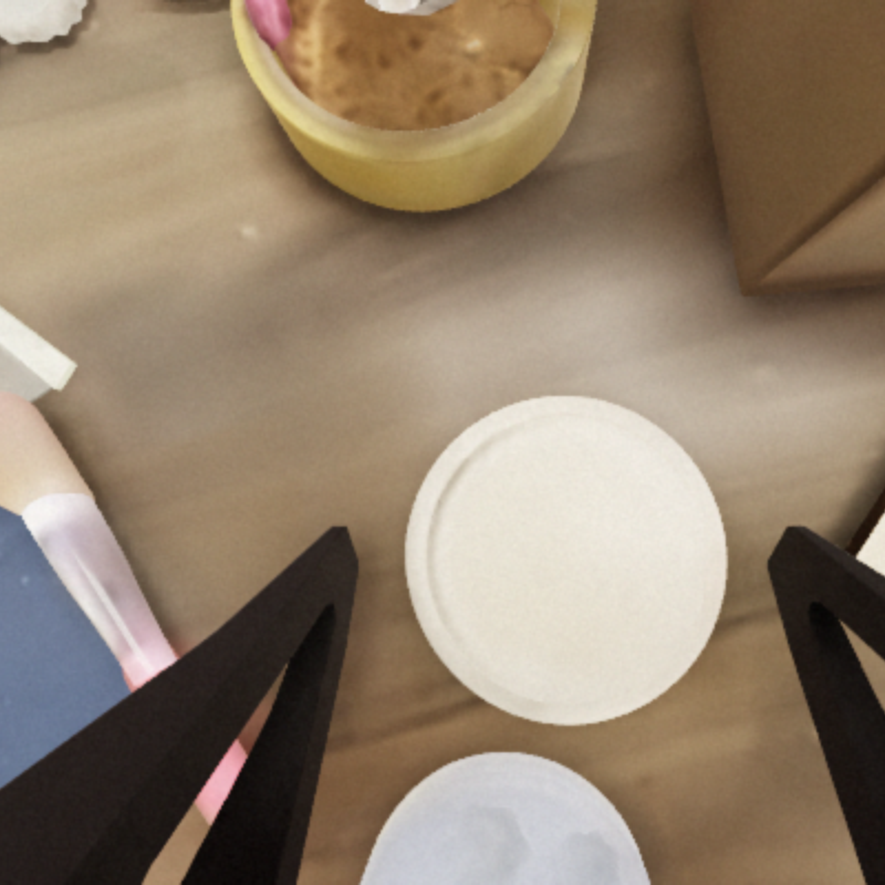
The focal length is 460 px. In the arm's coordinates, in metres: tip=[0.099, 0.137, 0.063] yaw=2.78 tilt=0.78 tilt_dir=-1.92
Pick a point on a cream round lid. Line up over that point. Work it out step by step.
Cream round lid: at (591, 498)
Where the gripper would land: (559, 537)
Error right in the image: about 0.008 m
Error up in the image: about 0.010 m
Image right, in the arm's axes = (cos(yaw), sin(yaw)) = (cos(2.78), sin(2.78)) = (-0.935, 0.354)
Image up, in the arm's axes = (-sin(yaw), cos(yaw)) = (-0.354, -0.935)
Move = error right * image right + error up * image up = 0.008 * (-0.935, 0.354) + 0.010 * (-0.354, -0.935) = (-0.011, -0.007) m
New position = tip + move = (0.099, 0.137) + (-0.011, -0.007) = (0.088, 0.130) m
Length of the move = sqrt((-0.011)^2 + (-0.007)^2) = 0.013 m
Already lined up (within 0.02 m)? 0.013 < 0.02, so yes
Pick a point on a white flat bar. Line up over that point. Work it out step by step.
White flat bar: at (18, 350)
Where the gripper would land: (559, 537)
Error right in the image: about -0.145 m
Error up in the image: about 0.049 m
Image right, in the arm's axes = (cos(yaw), sin(yaw)) = (cos(2.78), sin(2.78)) = (-0.935, 0.354)
Image up, in the arm's axes = (-sin(yaw), cos(yaw)) = (-0.354, -0.935)
Move = error right * image right + error up * image up = -0.145 * (-0.935, 0.354) + 0.049 * (-0.354, -0.935) = (0.118, -0.097) m
New position = tip + move = (0.099, 0.137) + (0.118, -0.097) = (0.217, 0.040) m
Length of the move = sqrt(0.118^2 + (-0.097)^2) = 0.153 m
Already lined up (within 0.02 m)? 0.153 >= 0.02, so no
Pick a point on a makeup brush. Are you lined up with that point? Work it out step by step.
Makeup brush: at (7, 454)
Where the gripper would land: (559, 537)
Error right in the image: about -0.130 m
Error up in the image: about 0.019 m
Image right, in the arm's axes = (cos(yaw), sin(yaw)) = (cos(2.78), sin(2.78)) = (-0.935, 0.354)
Image up, in the arm's axes = (-sin(yaw), cos(yaw)) = (-0.354, -0.935)
Move = error right * image right + error up * image up = -0.130 * (-0.935, 0.354) + 0.019 * (-0.354, -0.935) = (0.115, -0.064) m
New position = tip + move = (0.099, 0.137) + (0.115, -0.064) = (0.214, 0.073) m
Length of the move = sqrt(0.115^2 + (-0.064)^2) = 0.132 m
Lined up (within 0.02 m)? 0.132 >= 0.02, so no
